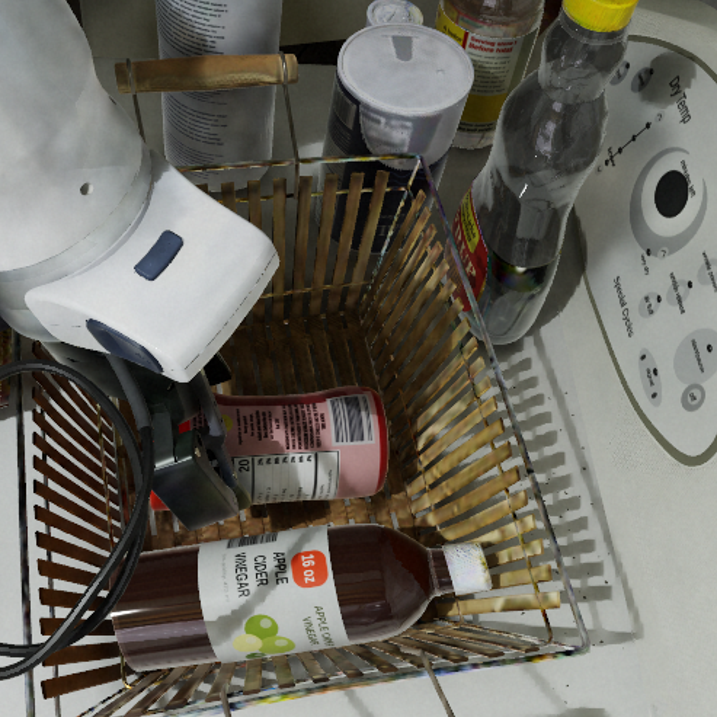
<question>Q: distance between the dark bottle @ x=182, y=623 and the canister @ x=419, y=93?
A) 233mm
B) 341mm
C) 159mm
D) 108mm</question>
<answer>B</answer>
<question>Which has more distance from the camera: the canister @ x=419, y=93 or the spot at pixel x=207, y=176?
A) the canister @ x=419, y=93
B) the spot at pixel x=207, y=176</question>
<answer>B</answer>
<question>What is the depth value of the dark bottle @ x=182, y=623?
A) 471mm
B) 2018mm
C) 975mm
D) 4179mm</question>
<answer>A</answer>
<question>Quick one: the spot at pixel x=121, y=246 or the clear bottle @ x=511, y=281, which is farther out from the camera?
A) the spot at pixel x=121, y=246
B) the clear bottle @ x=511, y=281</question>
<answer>B</answer>
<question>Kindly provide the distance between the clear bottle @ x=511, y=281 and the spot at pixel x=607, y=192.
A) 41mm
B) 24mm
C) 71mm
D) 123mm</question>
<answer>D</answer>
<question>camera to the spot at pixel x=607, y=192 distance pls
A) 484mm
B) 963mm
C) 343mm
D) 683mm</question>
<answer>D</answer>
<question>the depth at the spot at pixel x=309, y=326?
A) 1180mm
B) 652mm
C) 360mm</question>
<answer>B</answer>
